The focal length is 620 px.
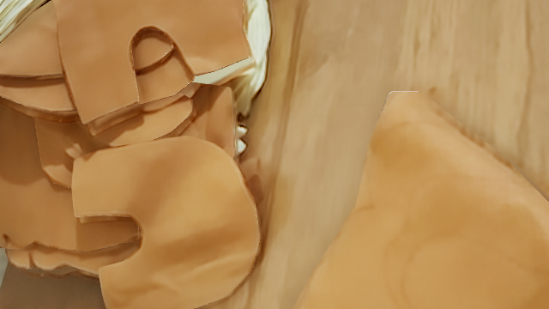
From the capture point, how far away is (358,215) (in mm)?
294

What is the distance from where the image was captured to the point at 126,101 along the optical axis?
336mm

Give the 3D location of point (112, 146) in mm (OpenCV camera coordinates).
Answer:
(-94, -5, 359)

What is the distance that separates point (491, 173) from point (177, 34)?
0.183 m

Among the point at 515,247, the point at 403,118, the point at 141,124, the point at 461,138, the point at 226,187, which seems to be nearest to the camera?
the point at 515,247

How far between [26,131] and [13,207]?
4.9cm

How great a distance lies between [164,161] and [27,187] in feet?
0.353

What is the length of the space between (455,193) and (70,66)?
0.222 m

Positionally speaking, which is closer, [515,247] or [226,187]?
[515,247]

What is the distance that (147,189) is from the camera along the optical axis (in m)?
0.340

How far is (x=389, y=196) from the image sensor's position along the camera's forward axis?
28.7cm

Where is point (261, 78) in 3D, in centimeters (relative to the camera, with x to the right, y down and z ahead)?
(-0.8, -4.4, 36.2)

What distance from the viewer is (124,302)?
35.5 centimetres

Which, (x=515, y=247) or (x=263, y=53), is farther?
(x=263, y=53)

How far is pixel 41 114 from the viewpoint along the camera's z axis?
386 millimetres

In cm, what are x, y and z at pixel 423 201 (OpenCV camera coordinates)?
(6.6, 2.1, 27.6)

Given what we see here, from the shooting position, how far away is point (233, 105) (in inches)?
14.05

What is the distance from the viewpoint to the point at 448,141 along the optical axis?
278 millimetres

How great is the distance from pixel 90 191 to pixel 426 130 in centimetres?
18.6

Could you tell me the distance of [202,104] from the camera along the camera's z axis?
0.357m

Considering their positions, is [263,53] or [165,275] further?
[263,53]

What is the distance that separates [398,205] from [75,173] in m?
0.183

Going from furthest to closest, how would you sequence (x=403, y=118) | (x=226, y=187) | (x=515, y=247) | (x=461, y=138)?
(x=226, y=187)
(x=403, y=118)
(x=461, y=138)
(x=515, y=247)
